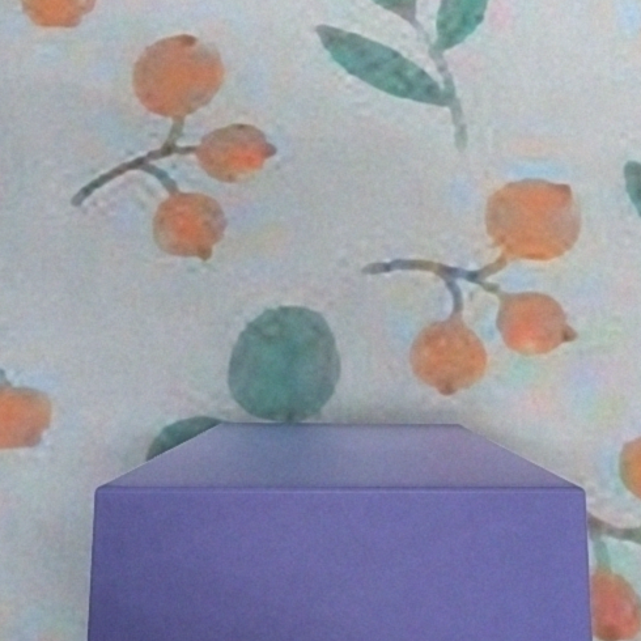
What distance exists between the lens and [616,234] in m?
0.135

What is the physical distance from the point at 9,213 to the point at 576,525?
0.170 m

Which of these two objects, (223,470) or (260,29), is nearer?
(223,470)

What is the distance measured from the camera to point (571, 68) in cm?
14.1

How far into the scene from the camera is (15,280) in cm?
14.4

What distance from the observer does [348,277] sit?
0.454 ft

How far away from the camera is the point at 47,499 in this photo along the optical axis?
137mm

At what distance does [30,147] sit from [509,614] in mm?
175

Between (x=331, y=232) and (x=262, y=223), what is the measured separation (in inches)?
0.86

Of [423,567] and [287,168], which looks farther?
[287,168]

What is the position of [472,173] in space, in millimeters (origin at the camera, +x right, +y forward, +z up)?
(48, 140, 47)

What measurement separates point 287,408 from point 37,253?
0.091 meters

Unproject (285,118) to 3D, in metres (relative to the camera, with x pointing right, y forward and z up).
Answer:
(-0.011, 0.145, 0.065)

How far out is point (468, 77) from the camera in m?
0.143

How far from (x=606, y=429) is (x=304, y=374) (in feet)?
0.303

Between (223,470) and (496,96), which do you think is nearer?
(223,470)

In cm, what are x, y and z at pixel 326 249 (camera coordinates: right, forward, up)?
(0.2, 14.0, 2.2)

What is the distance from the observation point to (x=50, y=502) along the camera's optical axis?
0.448 ft

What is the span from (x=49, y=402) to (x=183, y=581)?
9.9 centimetres

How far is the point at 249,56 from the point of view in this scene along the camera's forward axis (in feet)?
0.483

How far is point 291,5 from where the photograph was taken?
0.487ft
